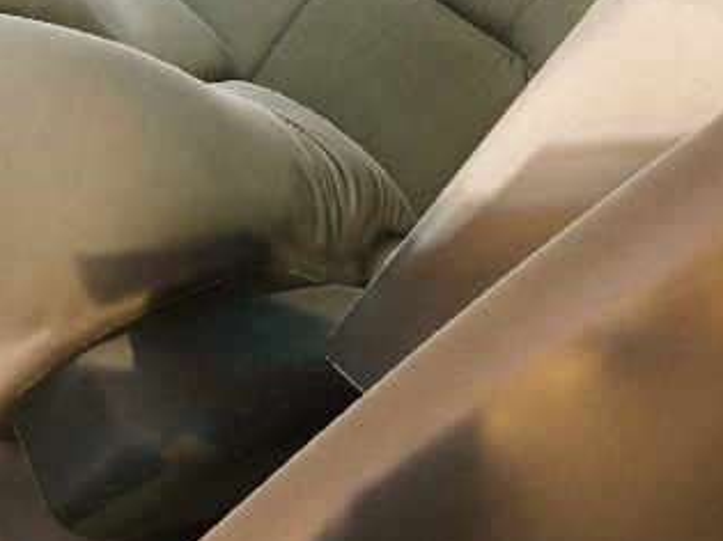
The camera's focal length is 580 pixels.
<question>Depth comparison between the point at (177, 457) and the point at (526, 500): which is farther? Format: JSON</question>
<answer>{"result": "point at (177, 457)"}</answer>
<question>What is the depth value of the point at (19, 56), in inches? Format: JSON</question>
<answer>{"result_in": 26.0}</answer>
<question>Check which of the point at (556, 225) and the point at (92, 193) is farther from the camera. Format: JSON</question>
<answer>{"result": "point at (92, 193)"}</answer>
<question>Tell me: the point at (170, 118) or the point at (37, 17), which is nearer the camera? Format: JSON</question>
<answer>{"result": "point at (170, 118)"}</answer>
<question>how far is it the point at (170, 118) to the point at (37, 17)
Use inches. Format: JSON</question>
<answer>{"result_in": 15.1}</answer>
